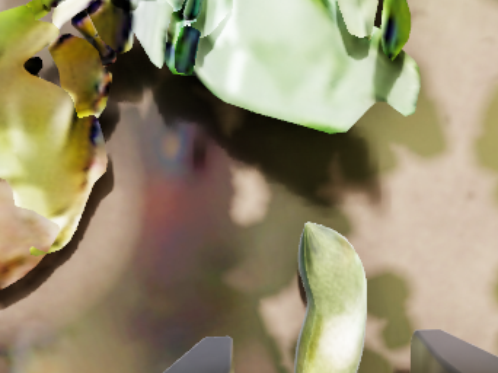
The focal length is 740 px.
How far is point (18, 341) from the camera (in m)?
0.120
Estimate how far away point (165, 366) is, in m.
0.122
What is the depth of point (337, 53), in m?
0.095
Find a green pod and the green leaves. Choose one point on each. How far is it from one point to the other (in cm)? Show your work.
Green pod: pixel (340, 332), depth ≈ 11.1 cm
Green leaves: pixel (299, 40), depth ≈ 9.6 cm
Difference across the image ≈ 4.2 cm
Depth difference = 11.1 − 9.6 = 1.5 cm
Distance = √(difference across the image² + depth difference²) = √(4.2² + 1.5²) = 4.5 cm
